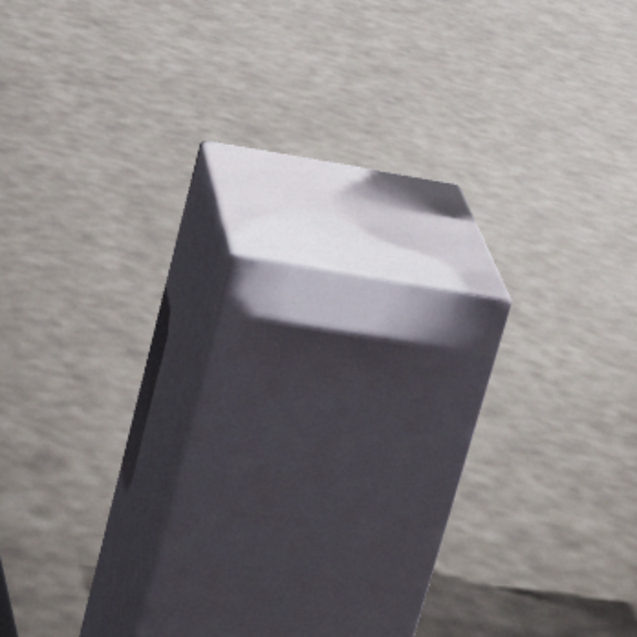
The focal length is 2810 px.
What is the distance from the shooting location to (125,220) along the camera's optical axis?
2.772 metres

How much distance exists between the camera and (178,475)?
1643 mm

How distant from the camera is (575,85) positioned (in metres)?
3.496

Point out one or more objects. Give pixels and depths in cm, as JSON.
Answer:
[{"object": "tall rectangular block", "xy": [370, 328], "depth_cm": 161.7}]

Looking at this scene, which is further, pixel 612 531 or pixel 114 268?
pixel 114 268

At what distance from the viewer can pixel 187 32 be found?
10.898ft

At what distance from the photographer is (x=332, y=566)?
1.685 metres

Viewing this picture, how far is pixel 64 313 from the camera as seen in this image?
2.549 metres

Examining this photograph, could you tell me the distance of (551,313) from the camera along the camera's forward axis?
9.251 feet

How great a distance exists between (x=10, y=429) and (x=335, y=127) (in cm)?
92.2

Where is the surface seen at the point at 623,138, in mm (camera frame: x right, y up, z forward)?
(366, 216, 3358)

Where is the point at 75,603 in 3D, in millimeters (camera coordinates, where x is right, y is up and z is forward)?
(-180, -211, 2108)

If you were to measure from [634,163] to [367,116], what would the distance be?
0.328m

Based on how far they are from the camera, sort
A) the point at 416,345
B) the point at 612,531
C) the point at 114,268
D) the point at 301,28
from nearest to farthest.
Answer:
the point at 416,345, the point at 612,531, the point at 114,268, the point at 301,28

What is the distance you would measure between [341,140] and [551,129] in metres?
0.326

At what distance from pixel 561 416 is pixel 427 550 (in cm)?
93.2

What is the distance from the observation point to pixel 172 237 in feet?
9.068
